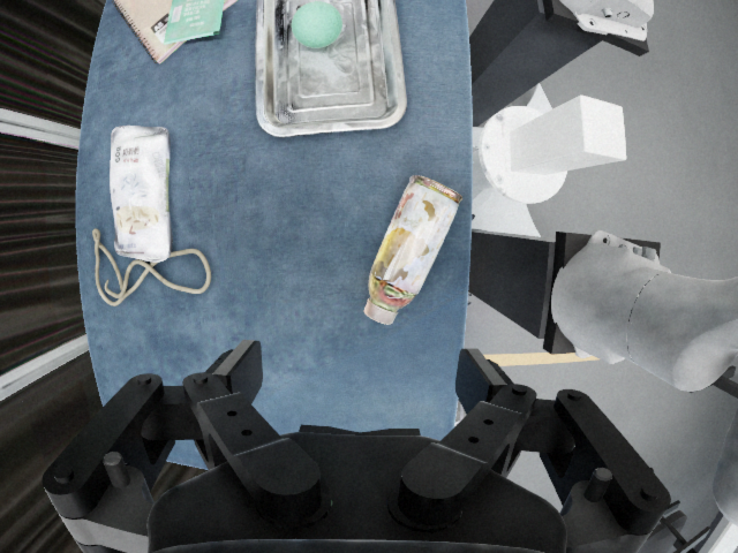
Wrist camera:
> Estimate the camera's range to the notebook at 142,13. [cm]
about 34.2 cm
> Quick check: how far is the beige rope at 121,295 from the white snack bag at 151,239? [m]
about 0.104 m
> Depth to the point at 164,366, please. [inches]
about 17.4 in
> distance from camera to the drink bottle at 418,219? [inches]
about 14.3 in
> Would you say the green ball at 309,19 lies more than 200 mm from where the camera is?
yep
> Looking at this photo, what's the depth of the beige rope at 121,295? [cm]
about 40.9 cm
